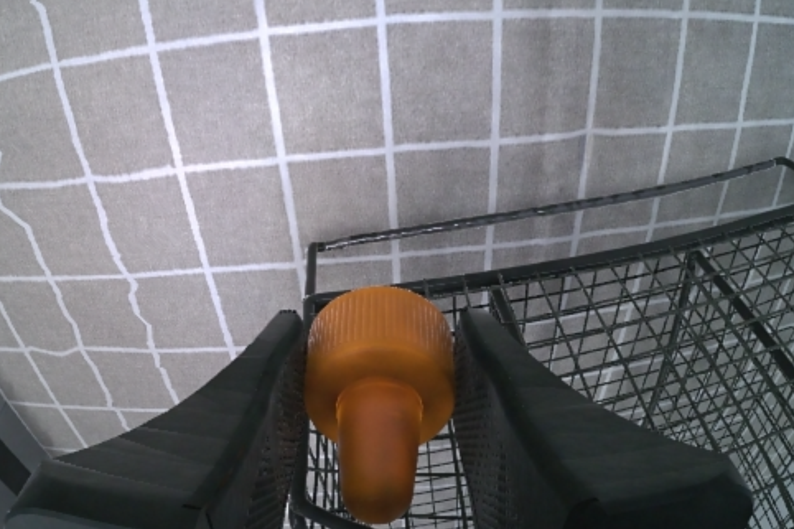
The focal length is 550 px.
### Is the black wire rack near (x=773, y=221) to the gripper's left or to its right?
right

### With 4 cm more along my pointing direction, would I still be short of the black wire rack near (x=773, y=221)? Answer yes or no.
Yes

